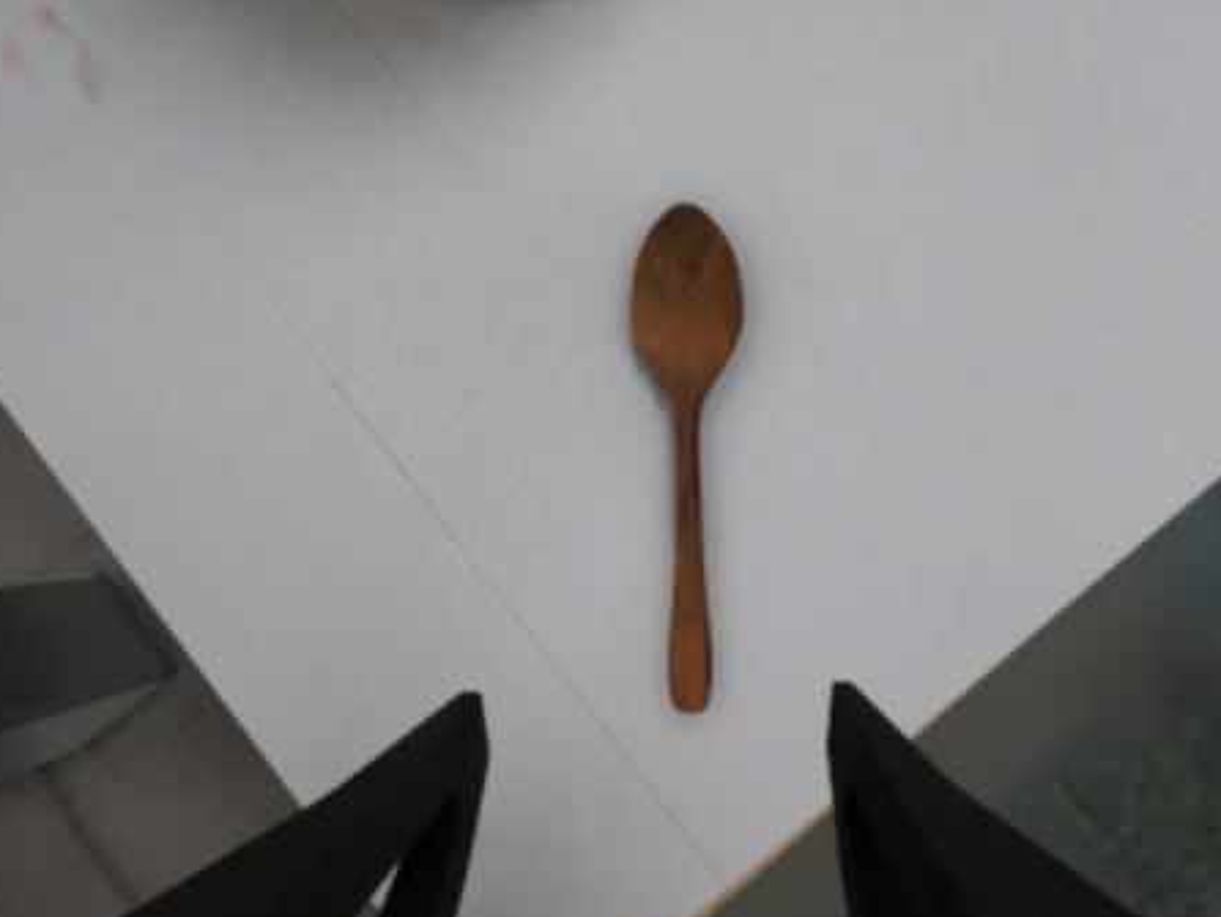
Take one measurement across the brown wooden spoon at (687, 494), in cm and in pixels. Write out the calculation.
Physical span ≈ 19.0 cm
Endpoints: (687, 202), (687, 714)
Span in the image = 714 - 202 = 512 px
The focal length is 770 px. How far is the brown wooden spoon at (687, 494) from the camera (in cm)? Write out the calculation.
Depth = focal length × physical span / span in the image = 770 × 19.0 / 512 = 28.6 cm
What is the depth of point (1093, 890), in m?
0.066
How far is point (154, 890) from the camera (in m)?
0.689
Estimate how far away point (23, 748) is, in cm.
59.7
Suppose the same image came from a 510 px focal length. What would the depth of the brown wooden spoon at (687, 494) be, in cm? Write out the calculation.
Depth = focal length × physical span / span in the image = 510 × 19.0 / 512 = 18.9 cm
